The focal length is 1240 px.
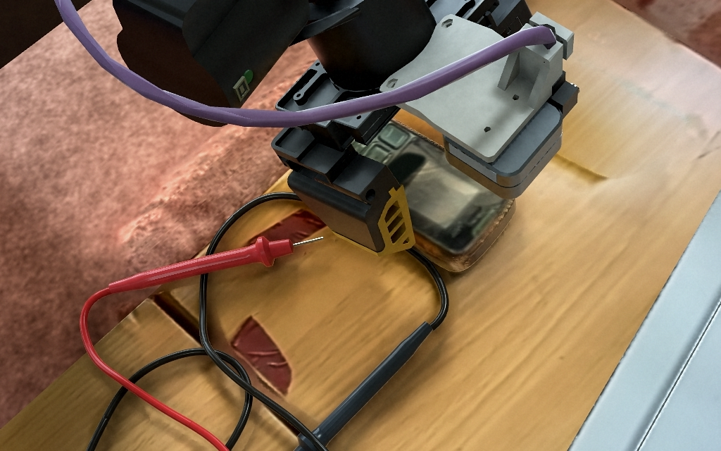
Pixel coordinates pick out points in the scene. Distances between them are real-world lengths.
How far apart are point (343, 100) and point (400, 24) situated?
0.049m

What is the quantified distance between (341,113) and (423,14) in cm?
12.5

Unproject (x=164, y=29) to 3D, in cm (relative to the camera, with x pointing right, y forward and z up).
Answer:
(-7.4, 47.2, 7.4)

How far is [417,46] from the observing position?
56.8 cm

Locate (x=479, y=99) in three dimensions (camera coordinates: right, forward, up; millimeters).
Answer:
(52, 541, 55)

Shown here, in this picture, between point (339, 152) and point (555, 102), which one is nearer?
point (555, 102)

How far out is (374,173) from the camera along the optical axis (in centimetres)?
57.7

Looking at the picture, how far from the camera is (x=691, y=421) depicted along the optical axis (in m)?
0.517

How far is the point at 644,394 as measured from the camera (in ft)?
1.729

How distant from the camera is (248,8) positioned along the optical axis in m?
0.492

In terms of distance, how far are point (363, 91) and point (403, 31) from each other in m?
0.035

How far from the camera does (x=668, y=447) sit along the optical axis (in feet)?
1.685

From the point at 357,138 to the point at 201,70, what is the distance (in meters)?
0.108

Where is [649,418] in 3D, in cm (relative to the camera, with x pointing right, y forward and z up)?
(12.1, 52.1, -8.1)

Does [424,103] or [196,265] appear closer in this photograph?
[424,103]

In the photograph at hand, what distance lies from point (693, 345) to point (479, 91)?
0.143 m

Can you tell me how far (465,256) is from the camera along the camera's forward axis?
65.0cm

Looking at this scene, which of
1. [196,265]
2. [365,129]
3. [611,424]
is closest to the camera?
[611,424]

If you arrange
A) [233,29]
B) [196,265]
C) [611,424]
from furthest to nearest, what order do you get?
[196,265] > [611,424] > [233,29]

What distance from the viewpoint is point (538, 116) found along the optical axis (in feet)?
1.779

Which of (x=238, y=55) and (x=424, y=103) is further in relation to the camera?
(x=424, y=103)

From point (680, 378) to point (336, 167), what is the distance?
0.599 ft

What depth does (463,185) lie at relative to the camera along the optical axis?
2.195 feet
